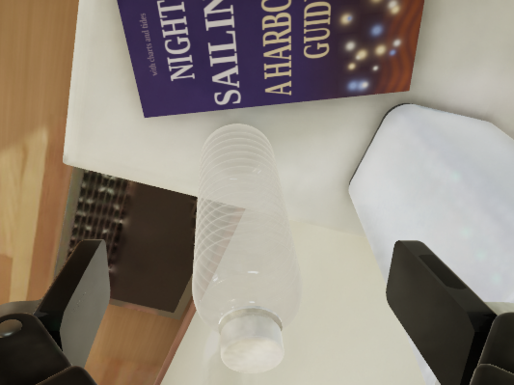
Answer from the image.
> Along the approach vector, what's the offset from the TCP to point (500,159) in centimeters? Leave out the unit.
12.4
> Along the approach vector, what's the offset from the TCP to the clear water bottle at (234,278) in centimeters? Leave out the unit.
4.9
> Along the approach vector, what's the offset from the TCP to point (488,51) in centimeters? Leave out the unit.
19.2
